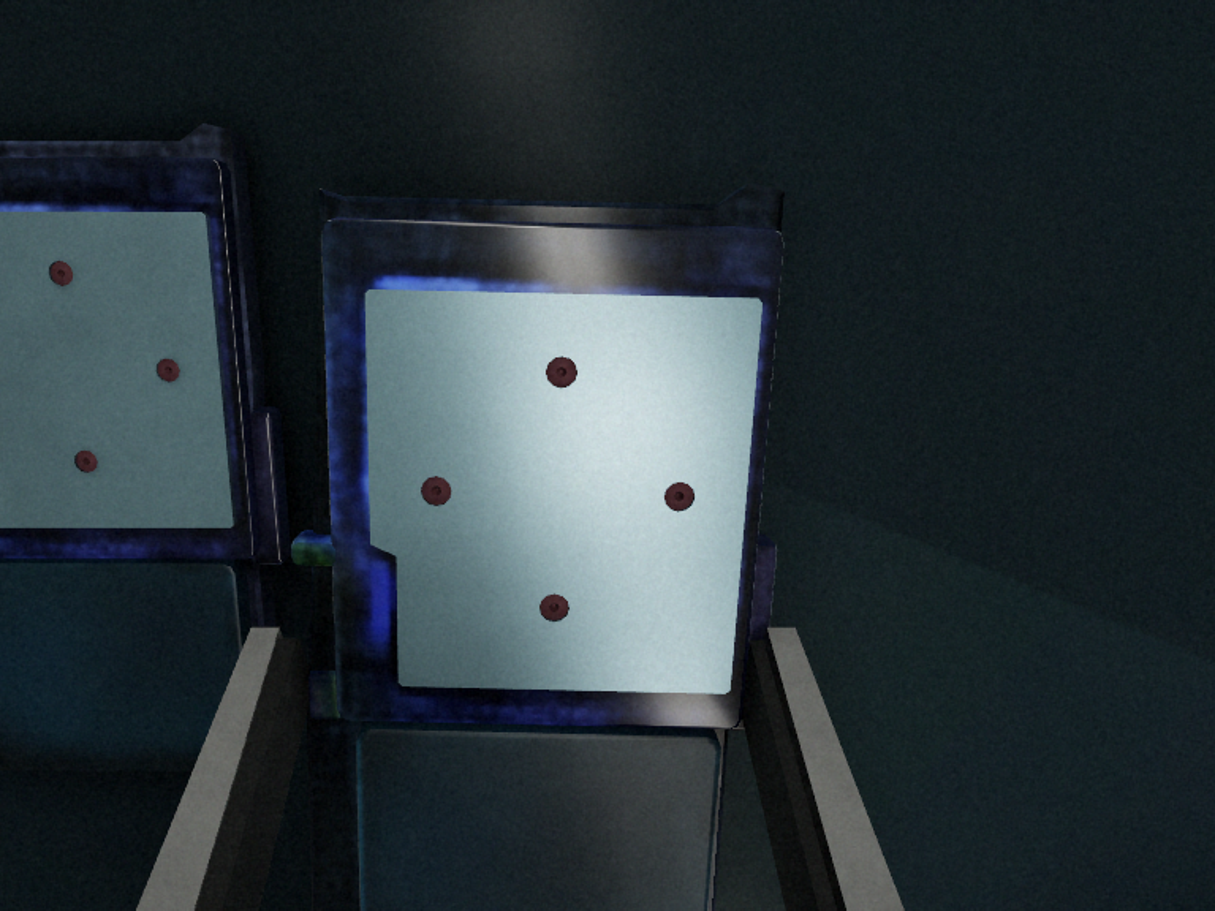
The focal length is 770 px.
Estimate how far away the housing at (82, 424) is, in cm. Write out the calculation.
Physical size ≈ 11.6 cm
Edge pixels: (66, 141), (102, 769)
Size in the image = sqrt((102 - 66)^2 + (769 - 141)^2) = 629 px
Depth = focal length * physical size / size in the image = 770 * 11.6 / 629 = 14.2 cm
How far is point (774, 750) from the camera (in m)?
0.10
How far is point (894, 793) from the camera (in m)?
0.17
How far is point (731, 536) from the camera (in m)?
0.10
